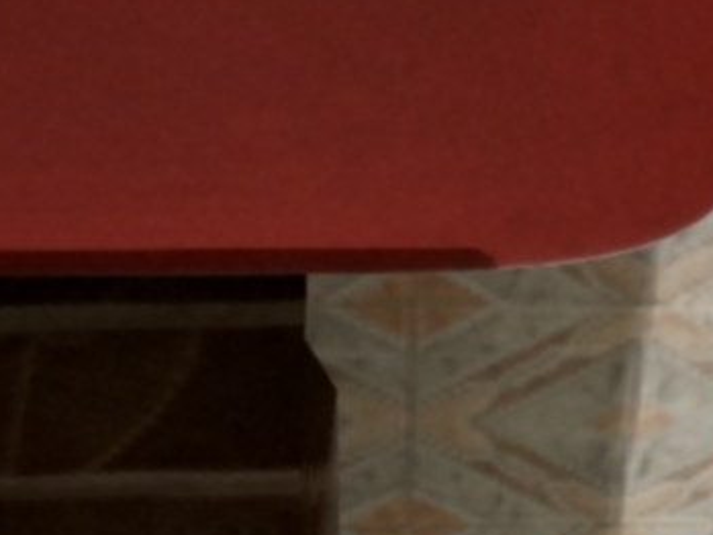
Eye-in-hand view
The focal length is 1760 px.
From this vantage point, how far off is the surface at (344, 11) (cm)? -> 89.6 cm
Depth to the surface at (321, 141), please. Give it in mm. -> 954 mm
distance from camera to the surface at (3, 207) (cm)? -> 98.8 cm
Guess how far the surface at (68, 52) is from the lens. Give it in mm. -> 914 mm
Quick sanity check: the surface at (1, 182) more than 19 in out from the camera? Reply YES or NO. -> YES
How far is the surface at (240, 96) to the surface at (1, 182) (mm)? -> 148 mm
